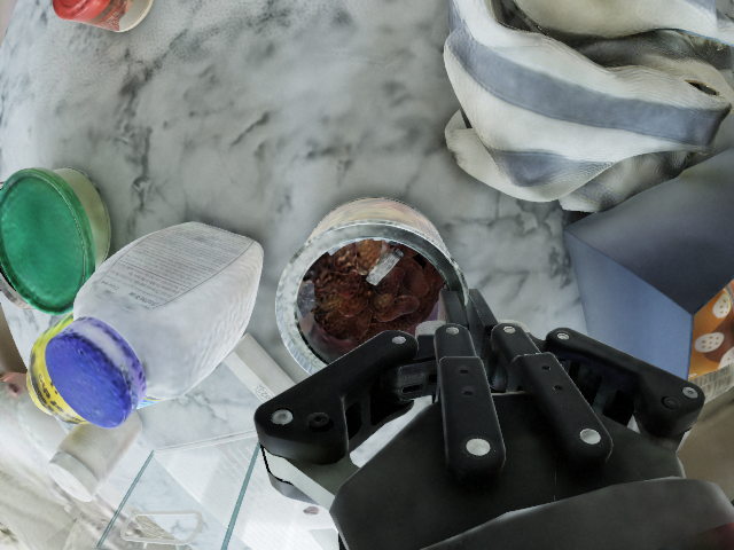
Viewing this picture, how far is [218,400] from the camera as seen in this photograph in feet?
0.88

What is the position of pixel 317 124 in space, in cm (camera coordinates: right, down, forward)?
(-2.7, -8.3, 19.6)

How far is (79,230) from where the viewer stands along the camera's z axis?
0.501ft

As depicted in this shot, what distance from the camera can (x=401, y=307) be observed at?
0.20m

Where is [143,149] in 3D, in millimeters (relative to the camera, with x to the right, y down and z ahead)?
(-141, -80, 202)

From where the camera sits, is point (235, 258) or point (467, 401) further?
point (235, 258)

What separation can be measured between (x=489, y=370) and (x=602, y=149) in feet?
0.35

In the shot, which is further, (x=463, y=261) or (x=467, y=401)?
(x=463, y=261)

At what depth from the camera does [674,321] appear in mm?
110

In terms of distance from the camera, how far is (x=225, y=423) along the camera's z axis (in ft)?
0.91

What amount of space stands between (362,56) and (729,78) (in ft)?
0.87

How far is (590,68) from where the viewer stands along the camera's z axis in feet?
0.33

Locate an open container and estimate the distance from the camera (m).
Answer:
(371, 226), 0.151 m

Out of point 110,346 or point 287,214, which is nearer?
point 110,346

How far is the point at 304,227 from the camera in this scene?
0.713 ft

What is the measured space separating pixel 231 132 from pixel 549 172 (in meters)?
0.17

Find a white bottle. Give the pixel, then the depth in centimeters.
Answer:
(182,293), 13.9 centimeters

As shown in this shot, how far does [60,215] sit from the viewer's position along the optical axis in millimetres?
151

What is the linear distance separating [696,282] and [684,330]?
19mm
